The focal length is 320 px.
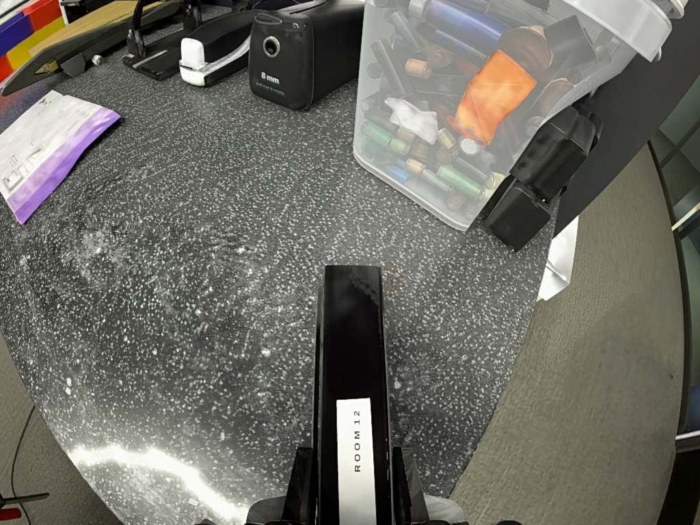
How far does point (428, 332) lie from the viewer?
0.702 ft

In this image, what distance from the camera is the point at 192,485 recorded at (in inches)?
5.61

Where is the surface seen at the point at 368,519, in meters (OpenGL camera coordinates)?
(0.006, -0.084, -0.080)

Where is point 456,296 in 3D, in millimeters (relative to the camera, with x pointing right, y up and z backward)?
(82, -26, -231)

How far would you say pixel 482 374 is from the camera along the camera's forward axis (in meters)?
0.203

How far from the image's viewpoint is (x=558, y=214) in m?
0.459

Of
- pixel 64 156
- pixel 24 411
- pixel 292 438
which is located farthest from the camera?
pixel 24 411

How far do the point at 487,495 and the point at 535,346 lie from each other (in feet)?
2.101

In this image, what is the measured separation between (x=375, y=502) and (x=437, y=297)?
0.541 ft

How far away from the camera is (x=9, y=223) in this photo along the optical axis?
0.650ft

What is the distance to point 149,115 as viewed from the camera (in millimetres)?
291

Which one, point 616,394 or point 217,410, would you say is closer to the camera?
point 217,410

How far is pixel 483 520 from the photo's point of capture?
793 mm

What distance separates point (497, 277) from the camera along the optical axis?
0.245m

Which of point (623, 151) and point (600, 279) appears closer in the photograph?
point (623, 151)

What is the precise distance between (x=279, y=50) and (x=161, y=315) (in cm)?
25.8

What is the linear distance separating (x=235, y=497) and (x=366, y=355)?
0.133 meters
